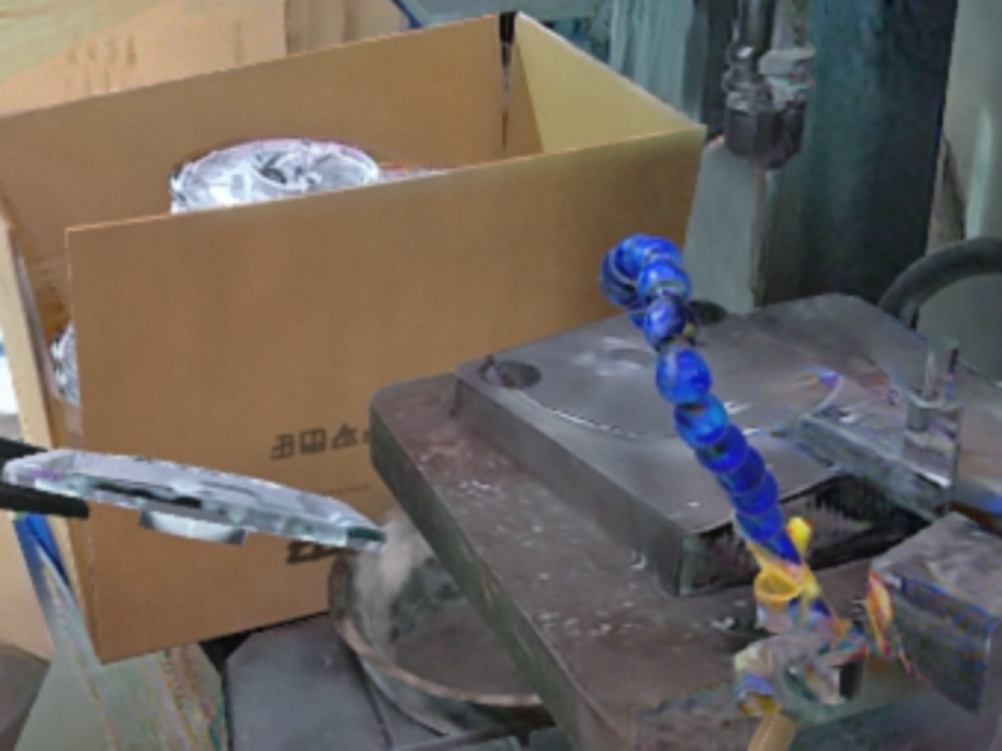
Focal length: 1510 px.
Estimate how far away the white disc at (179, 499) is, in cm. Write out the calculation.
Actual size ≈ 13.4 cm
Edge pixels: (5, 464), (387, 541)
Size in pixels = √((387 - 5)² + (541 - 464)²) = 390 px
Distance from the camera = focal length · actual size / size in pixels = 1510 · 13.4 / 390 = 51.9 cm
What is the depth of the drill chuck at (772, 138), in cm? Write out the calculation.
Actual size ≈ 2.8 cm
Edge pixels: (724, 138), (803, 138)
Size in pixels = 803 - 724 = 79 px
Distance from the camera = focal length · actual size / size in pixels = 1510 · 2.8 / 79 = 53.5 cm
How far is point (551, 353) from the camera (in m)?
0.66
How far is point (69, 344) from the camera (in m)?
1.07
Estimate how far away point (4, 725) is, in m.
0.88
